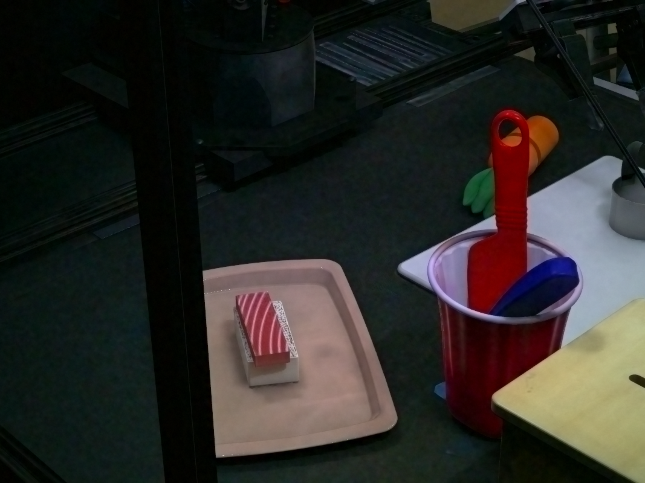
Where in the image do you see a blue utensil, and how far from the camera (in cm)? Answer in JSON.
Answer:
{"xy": [544, 279], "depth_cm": 80.0}

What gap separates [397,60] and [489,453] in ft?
2.12

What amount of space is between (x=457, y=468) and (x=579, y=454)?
16.5 cm

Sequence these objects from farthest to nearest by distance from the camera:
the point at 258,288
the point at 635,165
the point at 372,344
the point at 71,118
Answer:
the point at 71,118 → the point at 258,288 → the point at 372,344 → the point at 635,165

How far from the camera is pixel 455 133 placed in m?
1.30

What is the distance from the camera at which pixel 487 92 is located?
137.5 centimetres

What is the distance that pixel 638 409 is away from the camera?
2.488 feet

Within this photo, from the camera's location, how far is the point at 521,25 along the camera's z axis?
1.10 metres

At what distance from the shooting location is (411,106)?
1.35 metres

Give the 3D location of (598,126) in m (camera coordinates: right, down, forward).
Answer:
(0.226, -0.094, 1.114)

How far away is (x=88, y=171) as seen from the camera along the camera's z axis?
1243 millimetres

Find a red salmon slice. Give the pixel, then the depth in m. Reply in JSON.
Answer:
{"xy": [268, 330], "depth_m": 0.956}

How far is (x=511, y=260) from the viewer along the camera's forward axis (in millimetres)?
901

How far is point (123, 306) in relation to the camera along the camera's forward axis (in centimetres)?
105.1

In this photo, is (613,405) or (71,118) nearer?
(613,405)

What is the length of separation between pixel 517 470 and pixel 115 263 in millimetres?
442

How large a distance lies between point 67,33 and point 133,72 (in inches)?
32.99

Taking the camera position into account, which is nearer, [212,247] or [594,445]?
[594,445]

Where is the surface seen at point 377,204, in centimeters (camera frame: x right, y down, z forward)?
(4.8, -3.2, 118.2)
